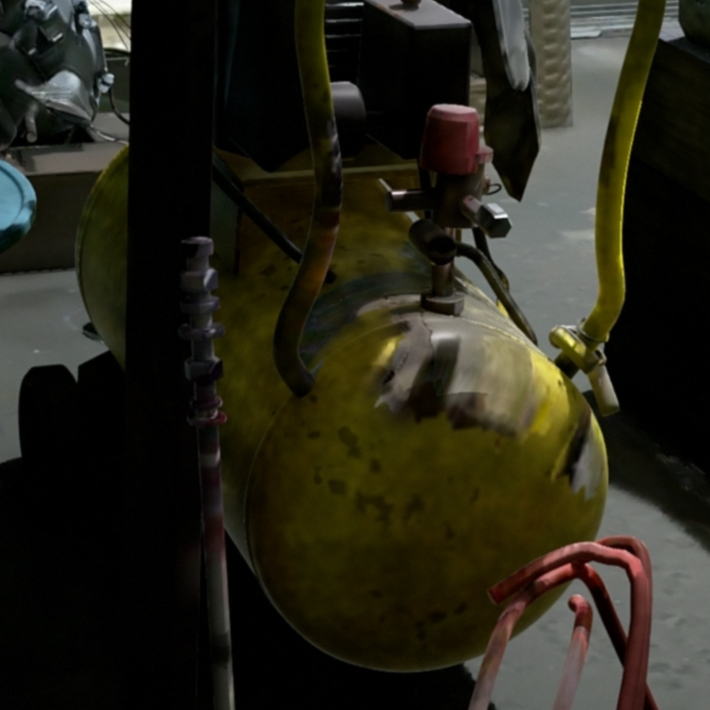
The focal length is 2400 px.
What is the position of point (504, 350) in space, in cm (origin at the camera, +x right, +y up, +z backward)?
(9.3, 0.3, -148.2)

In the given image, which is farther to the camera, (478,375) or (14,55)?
(14,55)

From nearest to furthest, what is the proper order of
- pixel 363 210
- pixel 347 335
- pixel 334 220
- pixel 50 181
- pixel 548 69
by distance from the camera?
pixel 334 220 → pixel 347 335 → pixel 363 210 → pixel 50 181 → pixel 548 69

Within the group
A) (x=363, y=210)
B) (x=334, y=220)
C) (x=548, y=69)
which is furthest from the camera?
(x=548, y=69)

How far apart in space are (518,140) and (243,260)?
21.7 cm

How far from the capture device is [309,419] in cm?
145.5

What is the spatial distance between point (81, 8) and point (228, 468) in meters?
0.956

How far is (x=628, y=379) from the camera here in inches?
82.71

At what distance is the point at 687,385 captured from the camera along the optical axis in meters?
2.010

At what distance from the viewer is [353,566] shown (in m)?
1.473

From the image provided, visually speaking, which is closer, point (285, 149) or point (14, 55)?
point (285, 149)

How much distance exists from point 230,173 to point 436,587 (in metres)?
0.322

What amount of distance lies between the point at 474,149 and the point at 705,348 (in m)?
0.605

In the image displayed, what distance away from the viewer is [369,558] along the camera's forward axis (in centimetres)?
147.2

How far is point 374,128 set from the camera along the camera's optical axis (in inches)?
59.09

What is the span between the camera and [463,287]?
5.184 ft

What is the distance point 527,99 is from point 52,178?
2.539 ft

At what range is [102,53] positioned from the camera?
2410 millimetres

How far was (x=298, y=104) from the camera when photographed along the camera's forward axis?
1.532 m

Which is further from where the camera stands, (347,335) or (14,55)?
(14,55)

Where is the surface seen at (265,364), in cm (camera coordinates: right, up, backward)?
(-5.7, -0.6, -152.1)

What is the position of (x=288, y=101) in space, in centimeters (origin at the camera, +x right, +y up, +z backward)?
(-4.2, 16.2, -153.3)
